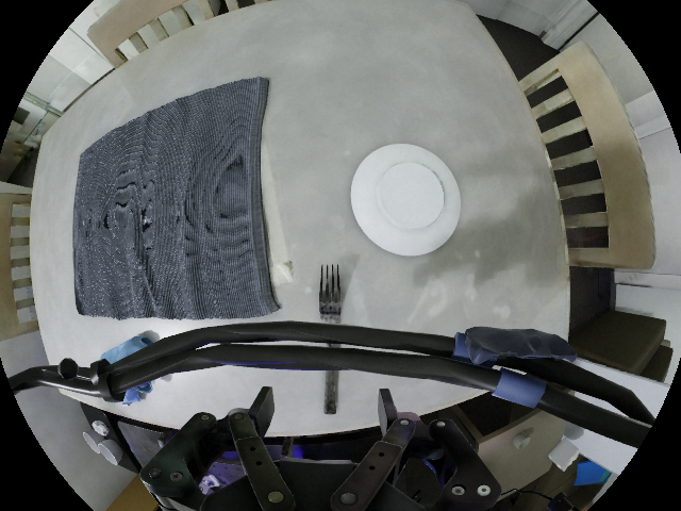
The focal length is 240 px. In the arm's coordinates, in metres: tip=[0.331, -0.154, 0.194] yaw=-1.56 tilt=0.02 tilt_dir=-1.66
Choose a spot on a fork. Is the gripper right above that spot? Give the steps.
Fork: pixel (331, 313)
Spot straight below the gripper: (329, 343)
Error right in the image ≈ 0.002 m
Error up in the image ≈ 0.033 m
Image right, in the arm's axes = (cos(yaw), sin(yaw)) = (cos(-1.56), sin(-1.56)) = (0.011, -1.000)
Image up, in the arm's axes = (-sin(yaw), cos(yaw)) = (1.000, 0.011)
Move = error right × image right + error up × image up = 0.002 × (0.011, -1.000) + 0.033 × (1.000, 0.011) = (0.033, -0.002) m
New position = tip + move = (0.331, -0.154) + (0.033, -0.002) = (0.364, -0.156) m
Length of the move = √(0.033² + (-0.002)²) = 0.033 m
Lined up (within 0.02 m)? 0.033 ≥ 0.02, so no
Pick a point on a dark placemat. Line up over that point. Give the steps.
Dark placemat: pixel (205, 240)
Spot straight below the gripper: (329, 343)
Error right in the image ≈ -0.152 m
Error up in the image ≈ 0.118 m
Image right, in the arm's axes = (cos(yaw), sin(yaw)) = (cos(-1.56), sin(-1.56)) = (0.011, -1.000)
Image up, in the arm's axes = (-sin(yaw), cos(yaw)) = (1.000, 0.011)
Move = error right × image right + error up × image up = -0.152 × (0.011, -1.000) + 0.118 × (1.000, 0.011) = (0.116, 0.153) m
New position = tip + move = (0.331, -0.154) + (0.116, 0.153) = (0.447, -0.001) m
Length of the move = √(0.116² + 0.153²) = 0.192 m
Lined up before moving (within 0.02 m)? 0.192 ≥ 0.02, so no
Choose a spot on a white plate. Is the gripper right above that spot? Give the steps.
White plate: pixel (386, 183)
Spot straight below the gripper: (329, 343)
Error right in the image ≈ 0.065 m
Error up in the image ≈ 0.179 m
Image right, in the arm's axes = (cos(yaw), sin(yaw)) = (cos(-1.56), sin(-1.56)) = (0.011, -1.000)
Image up, in the arm's axes = (-sin(yaw), cos(yaw)) = (1.000, 0.011)
Move = error right × image right + error up × image up = 0.065 × (0.011, -1.000) + 0.179 × (1.000, 0.011) = (0.180, -0.063) m
New position = tip + move = (0.331, -0.154) + (0.180, -0.063) = (0.511, -0.217) m
Length of the move = √(0.180² + (-0.063)²) = 0.191 m
Lined up (within 0.02 m)? 0.191 ≥ 0.02, so no
